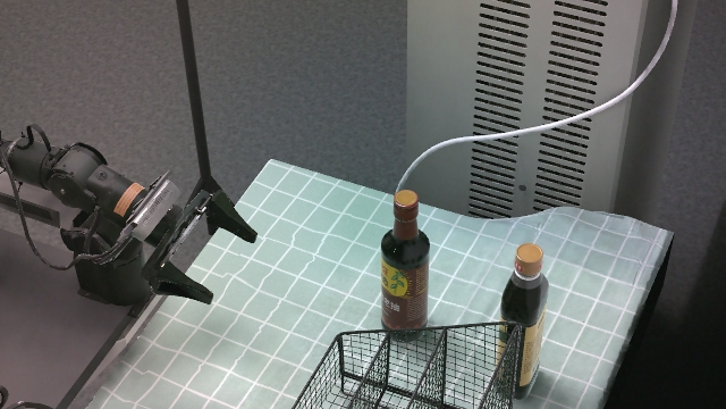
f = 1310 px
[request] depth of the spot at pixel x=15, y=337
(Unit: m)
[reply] approximately 1.73 m
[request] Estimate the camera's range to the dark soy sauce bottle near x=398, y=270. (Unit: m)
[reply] approximately 1.66 m
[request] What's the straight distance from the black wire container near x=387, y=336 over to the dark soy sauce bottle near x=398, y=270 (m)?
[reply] approximately 0.12 m
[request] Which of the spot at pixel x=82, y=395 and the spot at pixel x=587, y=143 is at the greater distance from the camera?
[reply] the spot at pixel x=82, y=395
